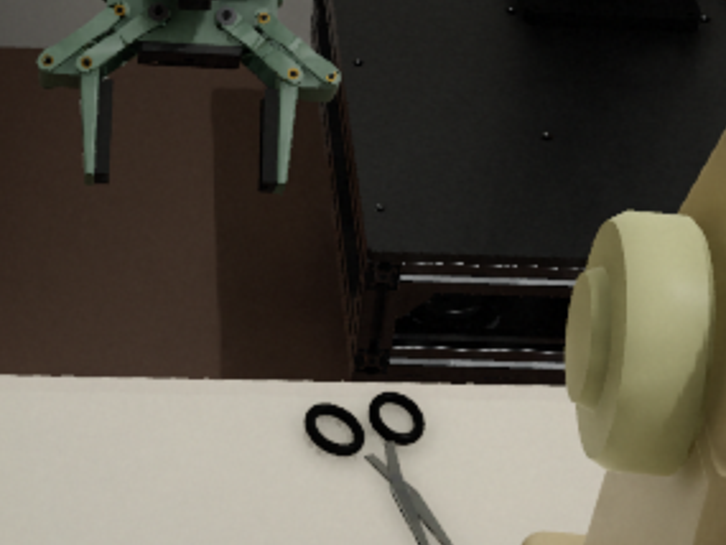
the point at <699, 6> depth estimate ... 2.03 m
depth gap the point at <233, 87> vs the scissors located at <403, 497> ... 1.65 m
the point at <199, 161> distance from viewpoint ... 2.38 m
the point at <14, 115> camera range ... 2.42 m
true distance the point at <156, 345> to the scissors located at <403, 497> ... 1.26 m
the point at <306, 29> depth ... 2.59 m
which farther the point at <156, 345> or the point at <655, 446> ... the point at <156, 345>
